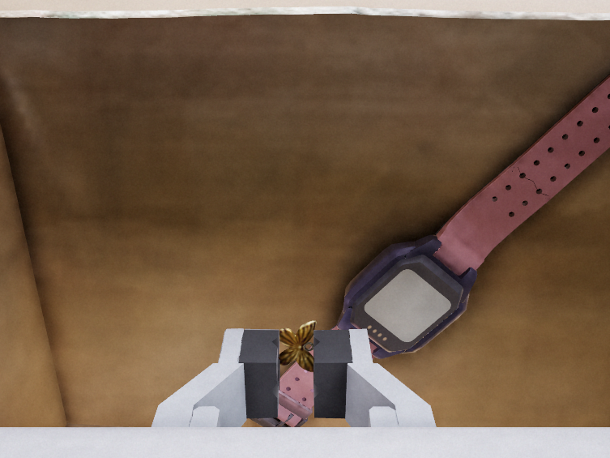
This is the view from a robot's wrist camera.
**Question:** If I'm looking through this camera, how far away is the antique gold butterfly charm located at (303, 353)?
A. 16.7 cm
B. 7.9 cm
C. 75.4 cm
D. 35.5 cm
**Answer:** A

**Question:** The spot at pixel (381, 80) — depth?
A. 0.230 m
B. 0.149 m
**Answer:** A

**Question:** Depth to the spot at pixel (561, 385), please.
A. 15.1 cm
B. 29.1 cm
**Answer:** B

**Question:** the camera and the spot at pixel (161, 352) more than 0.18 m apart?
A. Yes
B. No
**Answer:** A

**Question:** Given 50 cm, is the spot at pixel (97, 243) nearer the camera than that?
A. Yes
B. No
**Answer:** A

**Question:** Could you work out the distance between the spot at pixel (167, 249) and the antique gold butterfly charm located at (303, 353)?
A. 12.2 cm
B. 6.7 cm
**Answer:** A

